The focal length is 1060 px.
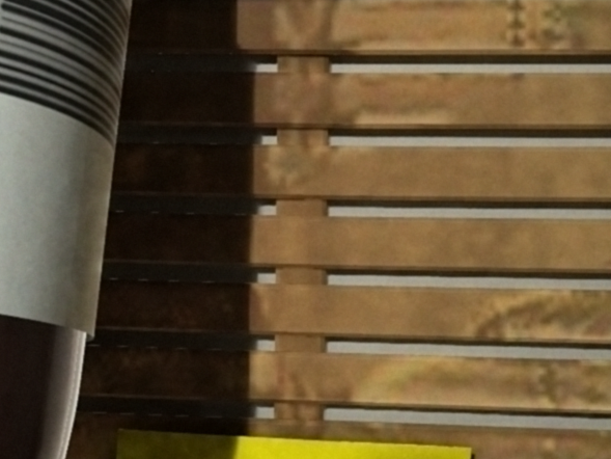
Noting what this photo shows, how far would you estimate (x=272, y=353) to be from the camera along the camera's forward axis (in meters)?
0.196

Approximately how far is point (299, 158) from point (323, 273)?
2.2 cm

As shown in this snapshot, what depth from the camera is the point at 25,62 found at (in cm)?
12.7

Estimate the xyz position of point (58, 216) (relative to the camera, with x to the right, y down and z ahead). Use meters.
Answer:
(-0.031, -0.002, 0.131)

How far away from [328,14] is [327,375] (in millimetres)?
65

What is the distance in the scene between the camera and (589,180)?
0.641ft

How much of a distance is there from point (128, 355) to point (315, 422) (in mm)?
37

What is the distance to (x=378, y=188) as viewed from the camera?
194mm

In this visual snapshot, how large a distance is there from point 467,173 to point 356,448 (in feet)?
0.173

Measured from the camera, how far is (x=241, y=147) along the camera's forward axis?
19.1 centimetres

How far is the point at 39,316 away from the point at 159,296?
0.064 metres

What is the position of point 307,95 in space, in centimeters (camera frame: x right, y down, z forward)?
(0.0, -2.4, 19.1)

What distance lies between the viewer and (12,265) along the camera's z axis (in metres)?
0.125

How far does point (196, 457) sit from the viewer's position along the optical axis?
190mm

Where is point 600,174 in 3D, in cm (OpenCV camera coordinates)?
(5.1, -1.0, 19.5)

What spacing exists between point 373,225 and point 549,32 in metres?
0.045

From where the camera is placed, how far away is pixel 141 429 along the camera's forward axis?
7.66 inches

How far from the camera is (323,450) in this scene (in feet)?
0.630
